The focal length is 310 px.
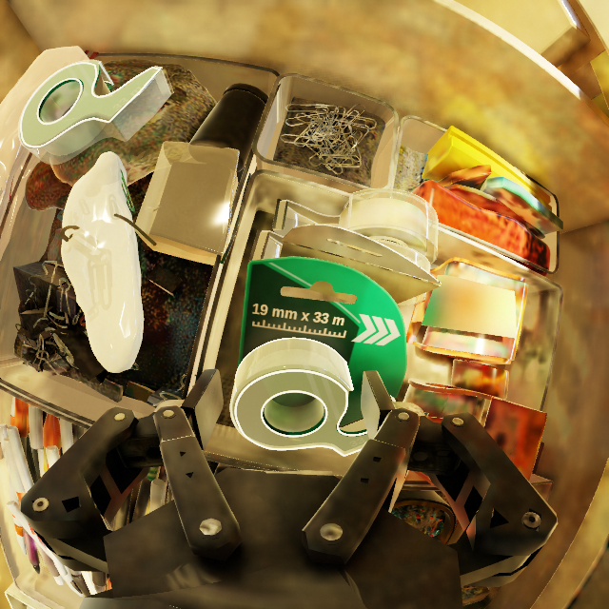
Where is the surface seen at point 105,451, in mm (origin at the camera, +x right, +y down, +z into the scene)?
(-65, 48, 79)

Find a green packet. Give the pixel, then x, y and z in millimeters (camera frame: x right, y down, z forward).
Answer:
(300,336), at (-2, 16, 153)

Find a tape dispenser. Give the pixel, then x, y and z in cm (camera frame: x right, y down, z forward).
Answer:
(94, 106), at (-10.4, -9.9, 10.9)

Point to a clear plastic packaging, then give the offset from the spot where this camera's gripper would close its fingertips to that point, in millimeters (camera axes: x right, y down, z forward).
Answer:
(481, 295), offset (103, -44, -2)

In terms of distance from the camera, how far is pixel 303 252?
133 millimetres

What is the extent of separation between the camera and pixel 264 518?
0.207ft

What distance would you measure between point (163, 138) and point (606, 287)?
0.342 meters

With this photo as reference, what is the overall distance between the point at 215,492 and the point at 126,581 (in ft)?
0.103

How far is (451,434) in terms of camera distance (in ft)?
0.295

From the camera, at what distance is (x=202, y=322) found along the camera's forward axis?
14.4 cm

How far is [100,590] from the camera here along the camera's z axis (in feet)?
0.405

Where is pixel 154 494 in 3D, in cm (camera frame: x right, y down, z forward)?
(-8.3, 10.5, 13.7)

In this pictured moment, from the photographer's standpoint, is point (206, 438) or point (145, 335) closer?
point (206, 438)

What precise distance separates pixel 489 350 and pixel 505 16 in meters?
0.262

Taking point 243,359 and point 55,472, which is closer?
point 55,472

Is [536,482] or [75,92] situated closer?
[75,92]

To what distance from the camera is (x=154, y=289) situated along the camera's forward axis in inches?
7.05

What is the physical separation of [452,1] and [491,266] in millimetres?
167

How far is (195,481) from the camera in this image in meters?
0.066

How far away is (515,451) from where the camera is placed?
0.114 meters
